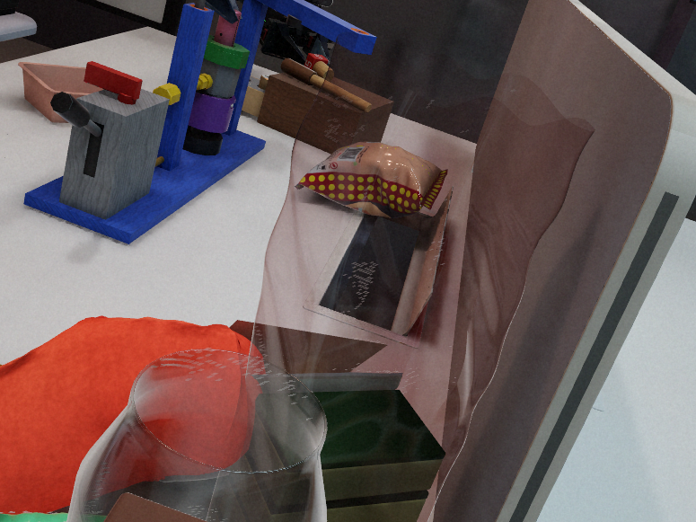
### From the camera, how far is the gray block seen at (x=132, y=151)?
Approximately 80.7 centimeters.

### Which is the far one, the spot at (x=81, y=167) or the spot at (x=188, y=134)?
The spot at (x=188, y=134).

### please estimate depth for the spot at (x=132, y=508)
Approximately 19.2 centimeters.

